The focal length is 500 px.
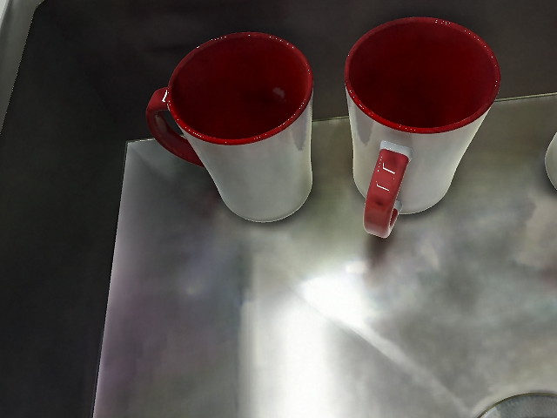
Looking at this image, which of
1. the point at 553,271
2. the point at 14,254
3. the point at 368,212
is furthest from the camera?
the point at 553,271

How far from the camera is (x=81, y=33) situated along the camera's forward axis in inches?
12.90

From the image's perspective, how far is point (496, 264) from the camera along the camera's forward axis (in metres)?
0.35

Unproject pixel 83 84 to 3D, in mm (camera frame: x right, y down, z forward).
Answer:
(-139, -89, 355)

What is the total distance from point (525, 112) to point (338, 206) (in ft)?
0.56

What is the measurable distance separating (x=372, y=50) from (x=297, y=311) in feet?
0.59

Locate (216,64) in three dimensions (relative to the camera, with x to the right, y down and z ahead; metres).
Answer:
(-0.041, -0.096, 0.329)

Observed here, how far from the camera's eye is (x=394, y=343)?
33.2cm

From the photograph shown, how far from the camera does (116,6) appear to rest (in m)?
0.31

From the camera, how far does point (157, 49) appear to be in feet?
1.12

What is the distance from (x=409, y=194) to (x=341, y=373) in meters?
0.13

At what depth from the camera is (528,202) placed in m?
0.36

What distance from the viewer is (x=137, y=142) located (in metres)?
0.43

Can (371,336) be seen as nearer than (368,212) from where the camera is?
No

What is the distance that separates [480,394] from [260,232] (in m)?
0.18

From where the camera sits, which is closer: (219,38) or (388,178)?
(388,178)

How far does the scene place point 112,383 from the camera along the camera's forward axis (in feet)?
1.09
